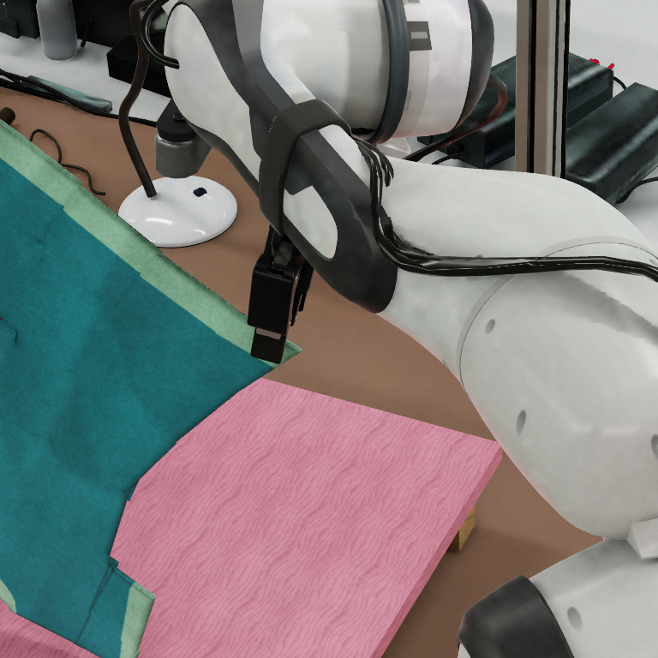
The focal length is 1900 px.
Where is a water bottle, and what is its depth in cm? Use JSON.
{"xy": [53, 21], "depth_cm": 260.9}
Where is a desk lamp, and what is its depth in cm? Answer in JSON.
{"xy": [170, 208], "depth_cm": 227.4}
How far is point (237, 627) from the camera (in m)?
1.63
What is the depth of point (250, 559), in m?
1.70
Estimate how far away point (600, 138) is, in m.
2.31
